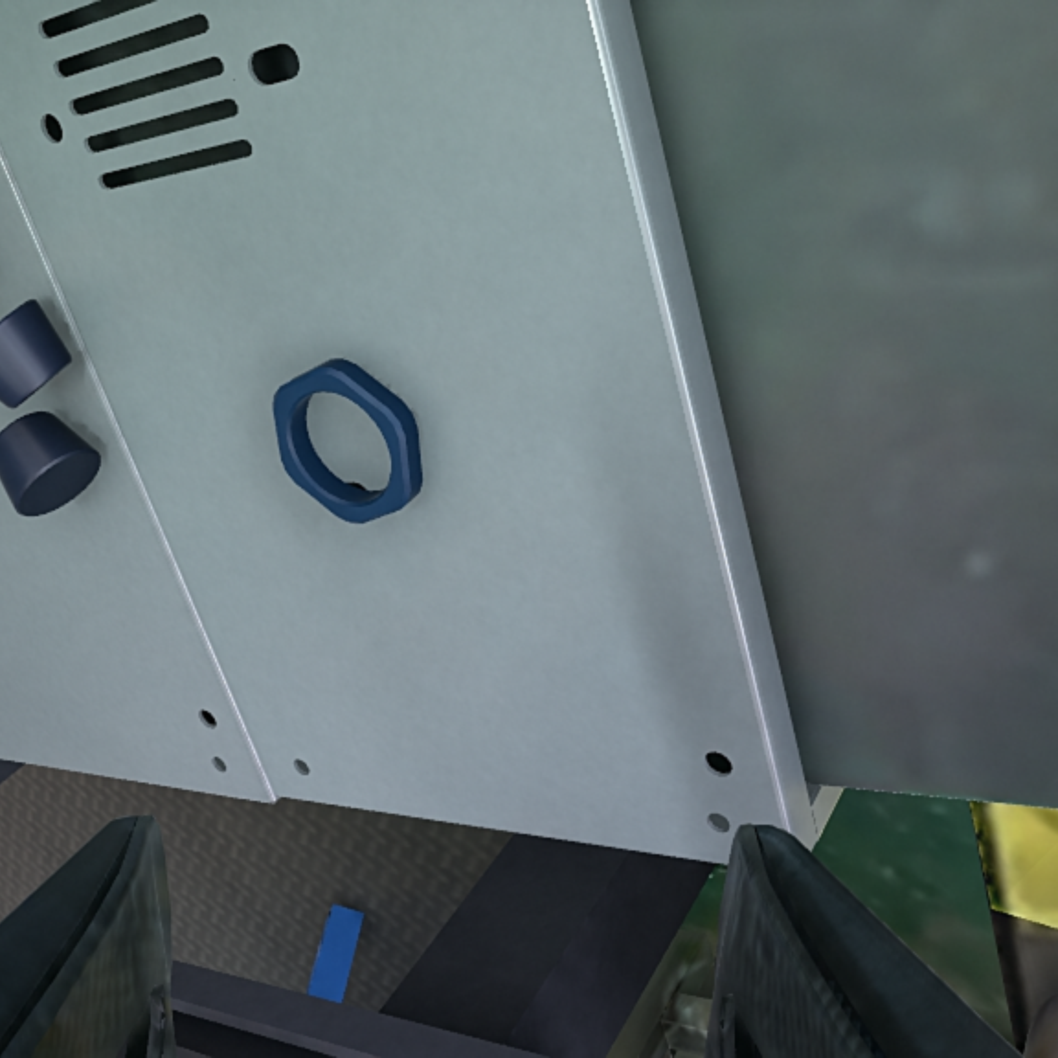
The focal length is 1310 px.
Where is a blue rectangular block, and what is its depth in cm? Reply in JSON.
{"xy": [342, 928], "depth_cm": 170.3}
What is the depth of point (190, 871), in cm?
191.6
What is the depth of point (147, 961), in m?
0.088
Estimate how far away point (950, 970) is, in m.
1.248
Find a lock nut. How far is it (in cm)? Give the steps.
Position in the image: (353, 511)
Edge pixels: (312, 368), (385, 514)
Apparent size = sqrt((385 - 312)**2 + (514 - 368)**2) = 163 px
True size ~ 2.6 cm
Distance = focal length * true size / apparent size = 1310 * 2.6 / 163 = 20.9 cm
